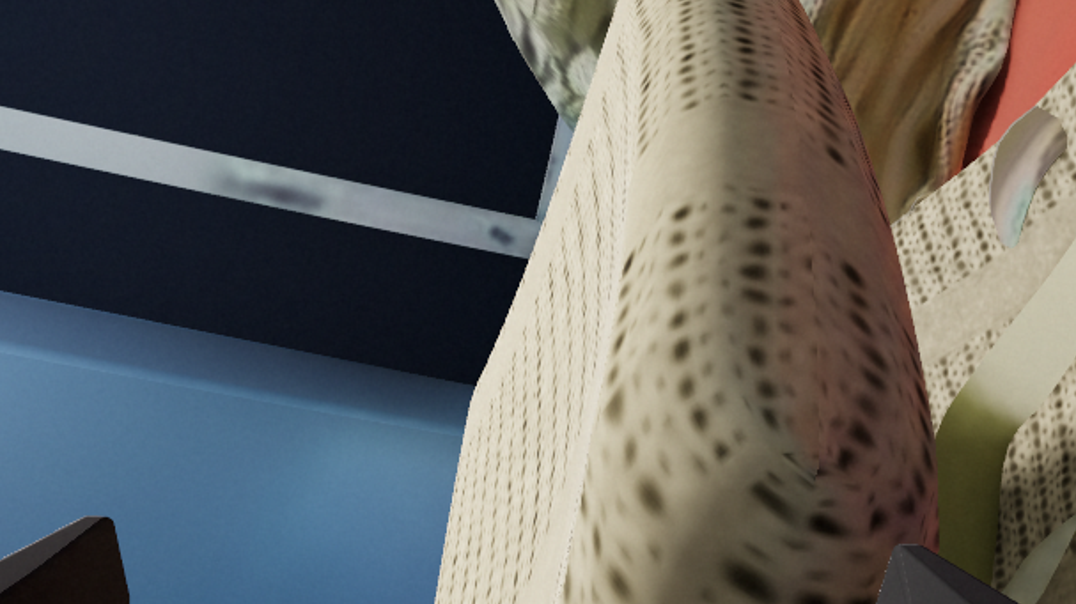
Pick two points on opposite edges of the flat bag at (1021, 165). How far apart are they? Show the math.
True size: about 6.5 cm
Endpoints: (993, 221), (1048, 113)
Apparent size = sqrt((1048 - 993)^2 + (221 - 113)^2) = 121 px
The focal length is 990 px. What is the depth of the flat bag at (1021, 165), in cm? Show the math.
Depth = focal length * true size / apparent size = 990 * 6.5 / 121 = 53.2 cm
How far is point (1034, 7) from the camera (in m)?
0.75
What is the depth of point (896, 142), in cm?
82.6
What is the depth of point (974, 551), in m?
0.53
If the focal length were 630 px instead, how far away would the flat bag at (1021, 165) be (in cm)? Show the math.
Depth = focal length * true size / apparent size = 630 * 6.5 / 121 = 33.8 cm
